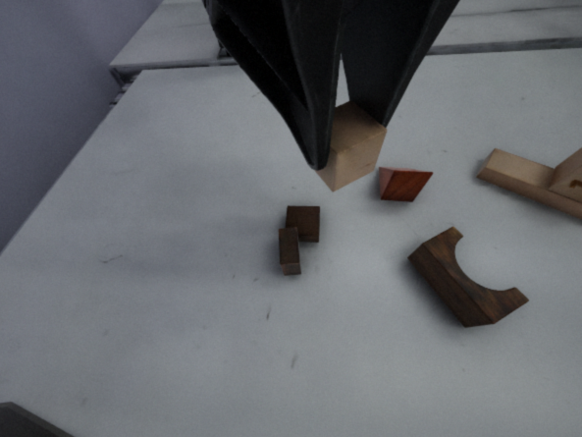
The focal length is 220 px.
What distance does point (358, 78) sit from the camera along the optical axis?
0.371ft

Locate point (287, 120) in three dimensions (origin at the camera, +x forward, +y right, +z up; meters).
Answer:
(0.115, -0.002, 0.050)

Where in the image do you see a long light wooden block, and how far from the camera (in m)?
[526, 173], 0.203 m

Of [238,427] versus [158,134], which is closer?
[238,427]

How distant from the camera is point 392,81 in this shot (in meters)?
0.096

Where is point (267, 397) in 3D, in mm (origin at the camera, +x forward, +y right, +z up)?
(148, -16, -120)

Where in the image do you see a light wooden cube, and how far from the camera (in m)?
(359,151), 0.113 m

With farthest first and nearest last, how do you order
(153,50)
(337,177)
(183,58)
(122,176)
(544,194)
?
(153,50) → (183,58) → (122,176) → (544,194) → (337,177)

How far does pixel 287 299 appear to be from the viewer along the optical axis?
0.588 feet

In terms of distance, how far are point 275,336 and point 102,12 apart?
1.891 feet

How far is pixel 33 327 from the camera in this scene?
0.184 meters

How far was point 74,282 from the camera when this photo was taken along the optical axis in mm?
202

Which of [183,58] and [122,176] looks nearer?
[122,176]

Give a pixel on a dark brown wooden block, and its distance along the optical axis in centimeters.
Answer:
(465, 304), 14.8 centimeters

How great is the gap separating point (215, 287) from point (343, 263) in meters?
0.110

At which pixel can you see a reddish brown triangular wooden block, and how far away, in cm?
[414,181], 18.8 cm

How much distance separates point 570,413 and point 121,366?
29.5cm

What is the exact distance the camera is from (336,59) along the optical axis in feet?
0.232

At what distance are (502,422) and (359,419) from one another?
0.084m

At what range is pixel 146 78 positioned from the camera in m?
0.374

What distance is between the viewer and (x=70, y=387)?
0.160 metres
